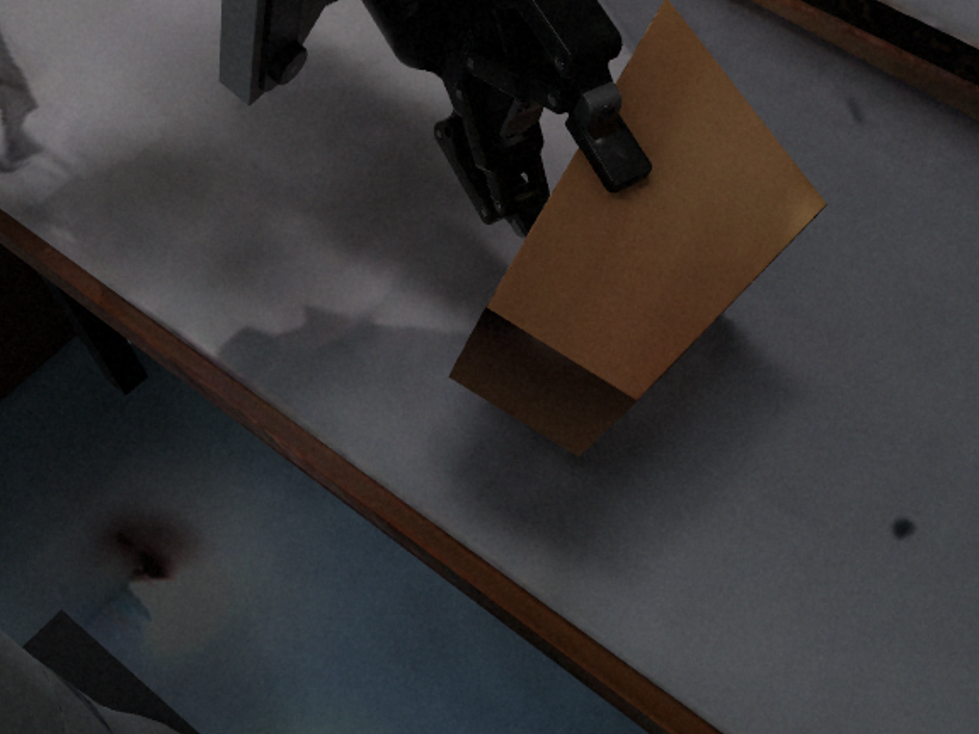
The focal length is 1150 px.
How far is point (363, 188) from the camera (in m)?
0.676
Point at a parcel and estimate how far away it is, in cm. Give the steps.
Position in the image: (675, 271)
Edges: (545, 435), (746, 100)
Size in the image = sqrt((746 - 545)^2 + (435 - 100)^2) = 391 px
Real size ≈ 17.1 cm
Distance from the camera = focal length * real size / size in the image = 1150 * 17.1 / 391 = 50.3 cm
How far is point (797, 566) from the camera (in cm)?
53.1
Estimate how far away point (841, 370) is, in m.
0.584
